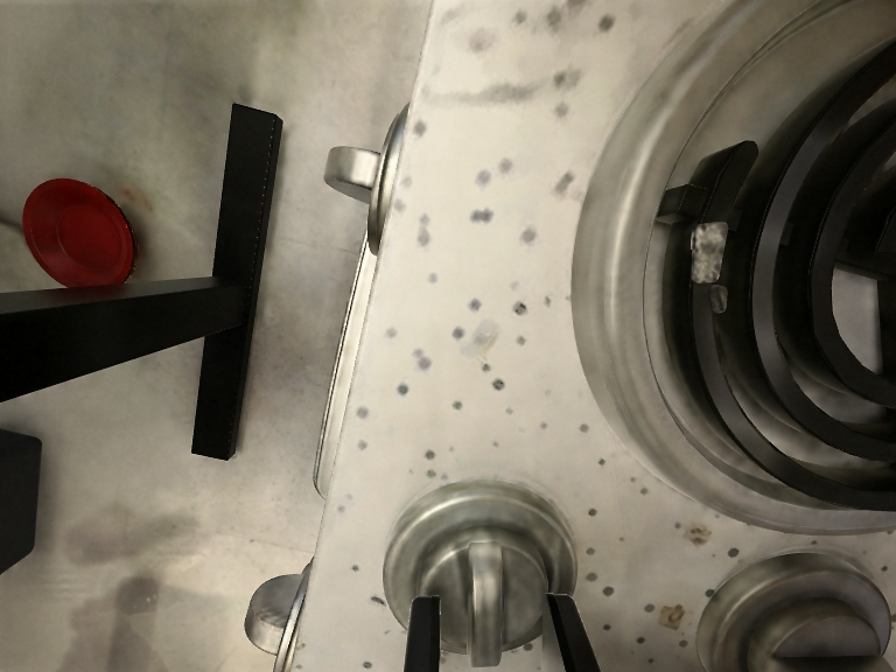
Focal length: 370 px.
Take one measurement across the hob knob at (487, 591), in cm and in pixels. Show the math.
True size ≈ 3.3 cm
Edges: (435, 545), (529, 629)
Apparent size = √((529 − 435)² + (629 − 545)²) = 126 px
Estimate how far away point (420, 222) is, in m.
0.086
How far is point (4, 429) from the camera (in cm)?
68.5
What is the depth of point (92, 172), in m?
0.609
